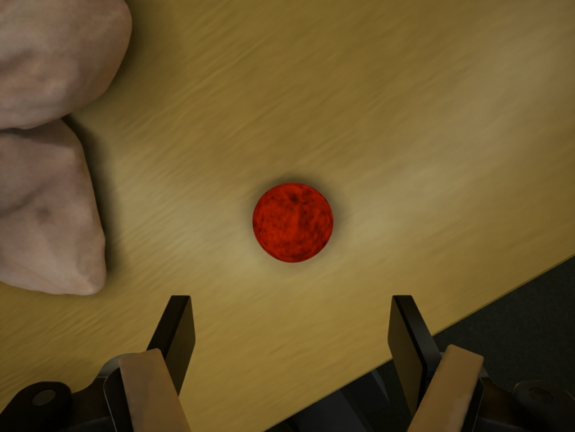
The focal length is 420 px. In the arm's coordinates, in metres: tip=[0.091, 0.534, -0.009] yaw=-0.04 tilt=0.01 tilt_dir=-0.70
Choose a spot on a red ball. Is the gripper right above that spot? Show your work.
Red ball: pixel (296, 221)
Where the gripper would land: (289, 249)
Offset right in the image: about 0.003 m
Offset up in the image: about 0.011 m
Image right, in the arm's axes = (cos(yaw), sin(yaw)) = (cos(-0.04), sin(-0.04)) = (0.999, -0.040)
Image up, in the arm's axes = (-sin(yaw), cos(yaw)) = (0.040, 0.999)
Move = offset right * image right + offset up * image up = 0.003 * (0.999, -0.040) + 0.011 * (0.040, 0.999) = (0.003, 0.011) m
New position = tip + move = (0.091, 0.534) + (0.003, 0.011) = (0.094, 0.545) m
Length of the move = sqrt(0.003^2 + 0.011^2) = 0.011 m
Lined up (within 0.02 m)? 0.011 < 0.02, so yes
